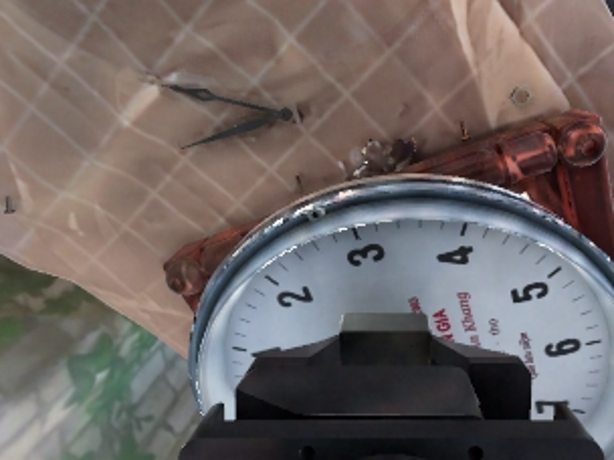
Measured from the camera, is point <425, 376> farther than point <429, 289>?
No

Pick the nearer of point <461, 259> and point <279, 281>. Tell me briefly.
Point <461, 259>.

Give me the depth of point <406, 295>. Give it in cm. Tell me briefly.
Around 20.8 cm.

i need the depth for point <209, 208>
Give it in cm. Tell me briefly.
Maybe 26.9 cm.

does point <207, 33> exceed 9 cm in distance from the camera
Yes

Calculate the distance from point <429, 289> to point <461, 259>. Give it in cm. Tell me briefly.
Close to 2.8 cm.

